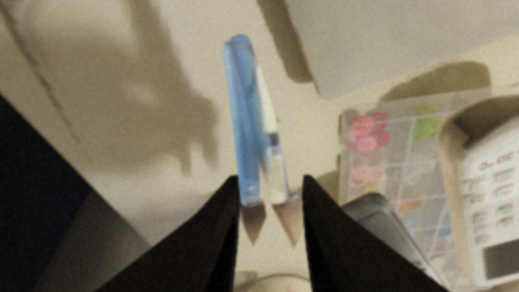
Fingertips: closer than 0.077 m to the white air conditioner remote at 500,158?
no
